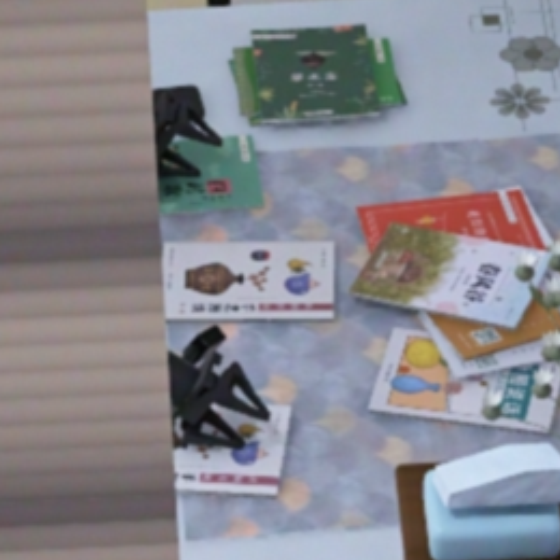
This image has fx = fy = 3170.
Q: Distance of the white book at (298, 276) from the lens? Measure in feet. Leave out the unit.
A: 13.7
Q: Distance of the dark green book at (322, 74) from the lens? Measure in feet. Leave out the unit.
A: 14.9
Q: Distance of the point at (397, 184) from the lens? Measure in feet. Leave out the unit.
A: 14.3
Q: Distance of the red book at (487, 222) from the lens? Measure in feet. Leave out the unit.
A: 14.0
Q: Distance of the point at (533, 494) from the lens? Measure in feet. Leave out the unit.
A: 11.1
